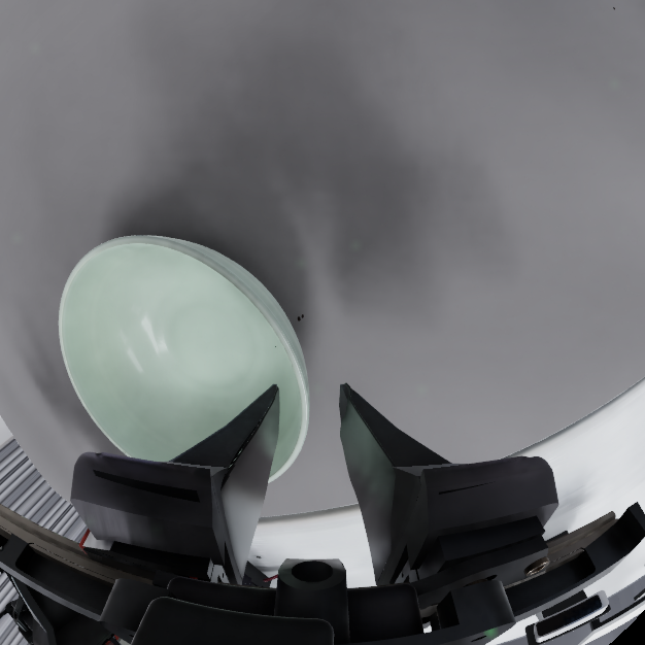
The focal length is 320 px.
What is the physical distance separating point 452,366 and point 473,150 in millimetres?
113

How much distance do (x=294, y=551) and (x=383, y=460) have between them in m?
0.259

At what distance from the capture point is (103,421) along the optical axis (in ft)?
0.491

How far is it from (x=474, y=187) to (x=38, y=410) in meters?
0.432

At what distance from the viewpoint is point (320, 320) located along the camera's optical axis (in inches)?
6.61

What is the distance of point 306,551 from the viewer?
25.1 centimetres

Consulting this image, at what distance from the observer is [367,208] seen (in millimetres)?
144

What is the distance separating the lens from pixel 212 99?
130 mm

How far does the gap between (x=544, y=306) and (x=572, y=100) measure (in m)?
0.117

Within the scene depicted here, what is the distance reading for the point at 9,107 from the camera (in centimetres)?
13.1

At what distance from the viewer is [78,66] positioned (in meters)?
0.121

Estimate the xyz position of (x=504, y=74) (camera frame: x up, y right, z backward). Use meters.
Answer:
(0.120, 0.095, -0.109)

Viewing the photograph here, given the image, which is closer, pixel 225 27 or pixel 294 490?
pixel 225 27

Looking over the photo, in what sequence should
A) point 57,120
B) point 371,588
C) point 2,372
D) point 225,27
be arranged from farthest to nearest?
point 2,372 > point 57,120 > point 225,27 > point 371,588

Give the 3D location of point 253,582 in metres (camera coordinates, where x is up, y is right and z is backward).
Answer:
(-0.282, -0.066, -0.263)

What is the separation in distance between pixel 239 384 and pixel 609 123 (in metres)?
0.270

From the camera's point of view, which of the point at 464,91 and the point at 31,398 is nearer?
the point at 464,91

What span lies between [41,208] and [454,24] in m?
0.292

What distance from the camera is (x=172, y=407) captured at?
0.597ft

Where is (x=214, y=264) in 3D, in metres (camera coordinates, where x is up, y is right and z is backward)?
(0.019, -0.036, -0.103)

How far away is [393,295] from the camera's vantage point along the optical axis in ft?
0.520

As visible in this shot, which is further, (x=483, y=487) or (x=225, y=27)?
(x=225, y=27)

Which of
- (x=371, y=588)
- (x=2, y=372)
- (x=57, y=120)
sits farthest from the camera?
(x=2, y=372)
